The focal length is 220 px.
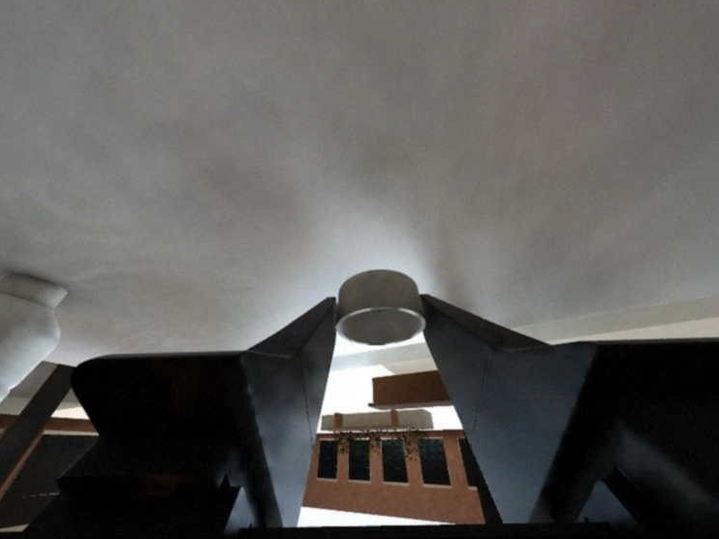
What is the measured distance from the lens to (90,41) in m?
0.07

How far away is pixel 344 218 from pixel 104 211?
13.4cm

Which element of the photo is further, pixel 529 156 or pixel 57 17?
pixel 529 156

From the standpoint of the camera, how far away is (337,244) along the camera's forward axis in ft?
0.48

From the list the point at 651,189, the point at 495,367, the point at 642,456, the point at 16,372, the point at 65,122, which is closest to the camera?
the point at 642,456

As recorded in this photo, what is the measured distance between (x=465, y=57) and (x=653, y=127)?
89 millimetres

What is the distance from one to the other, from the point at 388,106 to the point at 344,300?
0.256 feet

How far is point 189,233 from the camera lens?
135mm

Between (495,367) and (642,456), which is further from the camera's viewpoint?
(495,367)

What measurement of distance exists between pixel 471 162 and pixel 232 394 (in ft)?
0.40

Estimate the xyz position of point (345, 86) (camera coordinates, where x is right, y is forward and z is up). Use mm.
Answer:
(-5, 81, 67)

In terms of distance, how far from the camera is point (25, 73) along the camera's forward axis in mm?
75

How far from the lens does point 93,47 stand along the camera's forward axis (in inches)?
2.79

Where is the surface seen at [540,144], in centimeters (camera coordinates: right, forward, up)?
(7.9, 9.9, 5.5)

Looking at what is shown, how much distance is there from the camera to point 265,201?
11.8 cm

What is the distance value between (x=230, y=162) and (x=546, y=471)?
14.3 cm

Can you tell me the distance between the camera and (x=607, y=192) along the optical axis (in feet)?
0.39

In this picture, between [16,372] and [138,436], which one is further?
[16,372]

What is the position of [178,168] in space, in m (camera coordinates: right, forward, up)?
(-0.086, 0.103, 0.048)

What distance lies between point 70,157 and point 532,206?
22.8 cm

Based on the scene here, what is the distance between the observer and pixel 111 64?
0.244 feet

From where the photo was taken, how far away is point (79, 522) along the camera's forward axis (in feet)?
0.10

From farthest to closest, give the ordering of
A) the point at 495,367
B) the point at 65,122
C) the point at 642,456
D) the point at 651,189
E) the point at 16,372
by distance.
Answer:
the point at 16,372 > the point at 651,189 > the point at 65,122 > the point at 495,367 > the point at 642,456
